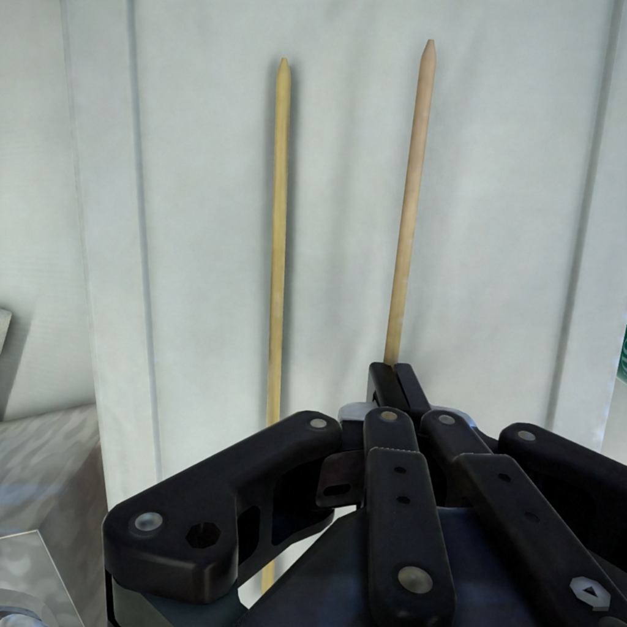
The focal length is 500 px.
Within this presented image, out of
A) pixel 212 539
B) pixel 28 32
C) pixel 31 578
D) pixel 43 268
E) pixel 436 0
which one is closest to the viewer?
pixel 212 539

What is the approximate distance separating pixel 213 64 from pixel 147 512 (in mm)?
141

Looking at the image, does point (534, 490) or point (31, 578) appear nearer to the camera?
point (534, 490)

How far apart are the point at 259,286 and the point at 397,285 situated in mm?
54

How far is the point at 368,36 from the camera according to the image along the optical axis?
16.3cm

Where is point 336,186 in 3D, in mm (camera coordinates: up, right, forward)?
(45, 8, 176)

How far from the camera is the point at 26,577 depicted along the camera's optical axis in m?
0.23

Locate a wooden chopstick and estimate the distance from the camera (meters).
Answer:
(425, 62), 0.139 meters

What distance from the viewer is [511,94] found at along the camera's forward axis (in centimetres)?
16.8

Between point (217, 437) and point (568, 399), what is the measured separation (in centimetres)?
14.0

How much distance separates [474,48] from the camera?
6.45 inches

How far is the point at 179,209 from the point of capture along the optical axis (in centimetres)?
17.8

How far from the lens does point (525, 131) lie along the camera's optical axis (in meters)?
0.17

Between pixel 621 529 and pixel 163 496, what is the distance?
0.10 meters

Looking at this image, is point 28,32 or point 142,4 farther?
point 28,32

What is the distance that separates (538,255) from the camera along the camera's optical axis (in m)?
0.18

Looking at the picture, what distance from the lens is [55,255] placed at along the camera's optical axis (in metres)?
0.31

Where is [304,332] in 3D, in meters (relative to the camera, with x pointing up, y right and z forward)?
(-0.007, -0.003, 0.191)
